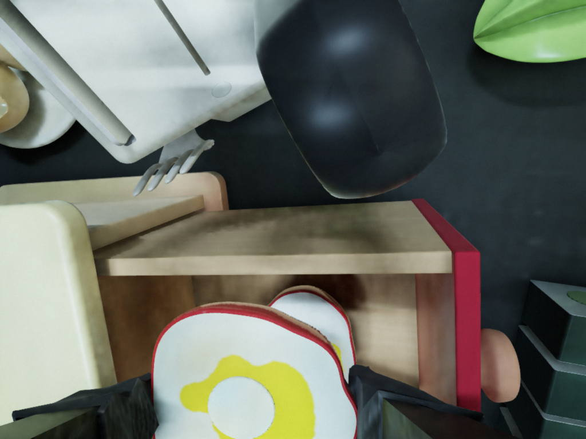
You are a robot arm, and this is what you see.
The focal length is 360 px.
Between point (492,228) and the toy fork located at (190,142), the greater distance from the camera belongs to point (492,228).
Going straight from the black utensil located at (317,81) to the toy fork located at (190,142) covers 9.6 cm.
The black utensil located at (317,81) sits 2.5 cm from the camera.
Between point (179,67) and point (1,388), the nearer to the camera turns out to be point (179,67).
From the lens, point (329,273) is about 9.3 cm away.
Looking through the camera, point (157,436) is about 9.4 cm away.
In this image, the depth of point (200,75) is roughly 7.8 cm.
